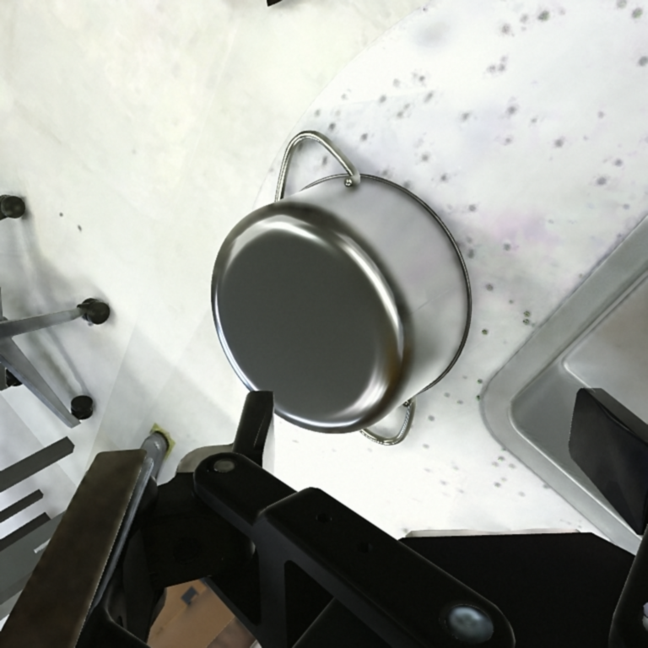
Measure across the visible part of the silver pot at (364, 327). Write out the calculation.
Physical span: about 12.6 cm
Edges: (232, 228), (447, 372)
Apparent span = sqrt((447 - 232)^2 + (372 - 228)^2) = 259 px
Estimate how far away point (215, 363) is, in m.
1.297
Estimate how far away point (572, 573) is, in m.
0.085
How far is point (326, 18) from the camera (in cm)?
86.5
